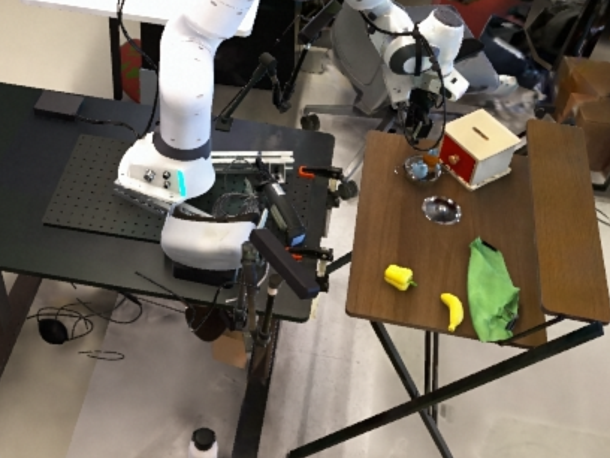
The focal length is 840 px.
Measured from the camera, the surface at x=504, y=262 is 2.06 m away.
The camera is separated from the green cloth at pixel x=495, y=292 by 1.96 m.
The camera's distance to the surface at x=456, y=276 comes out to 2.01 m.
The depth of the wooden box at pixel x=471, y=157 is 2.16 m.
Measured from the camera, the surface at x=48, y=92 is 2.16 m away.
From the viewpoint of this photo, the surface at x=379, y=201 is 2.15 m away.
